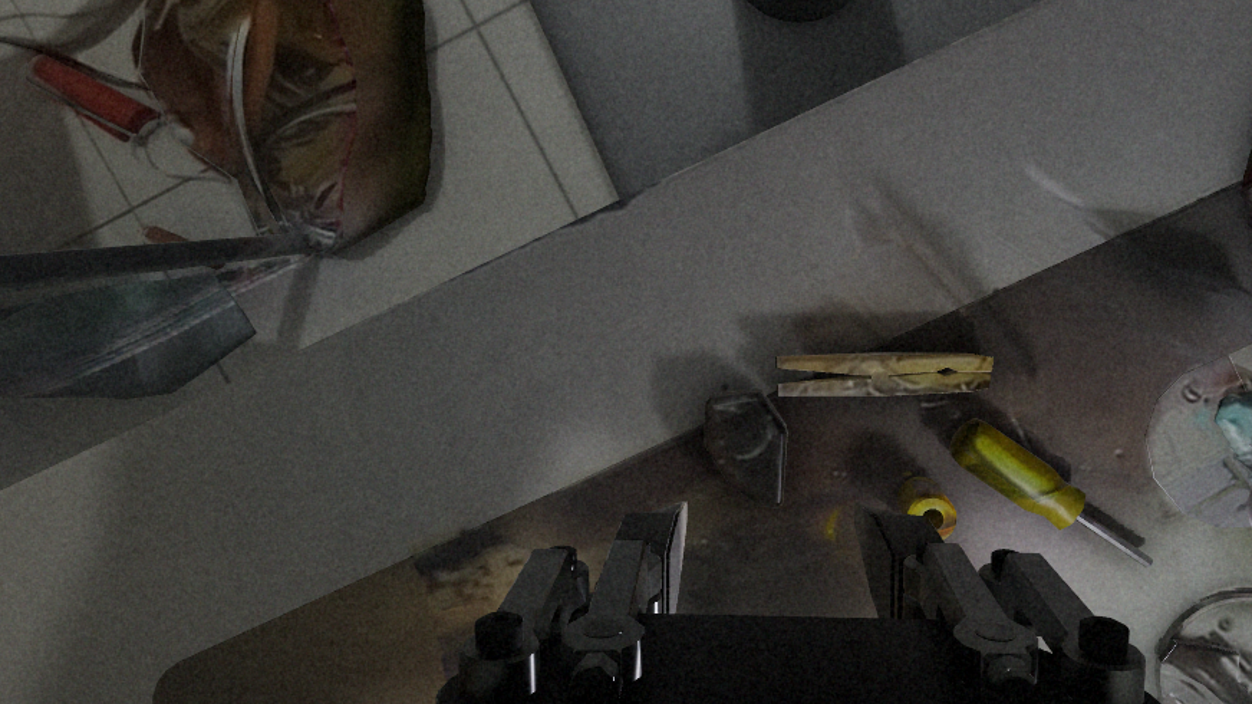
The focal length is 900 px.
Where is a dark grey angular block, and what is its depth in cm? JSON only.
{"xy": [751, 427], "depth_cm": 31.2}
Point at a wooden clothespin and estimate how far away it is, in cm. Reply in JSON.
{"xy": [922, 371], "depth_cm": 31.2}
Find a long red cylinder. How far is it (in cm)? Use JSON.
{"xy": [138, 117], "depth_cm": 103.0}
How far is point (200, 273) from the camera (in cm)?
108.2
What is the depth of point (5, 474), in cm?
110.7
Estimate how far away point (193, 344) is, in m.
0.790
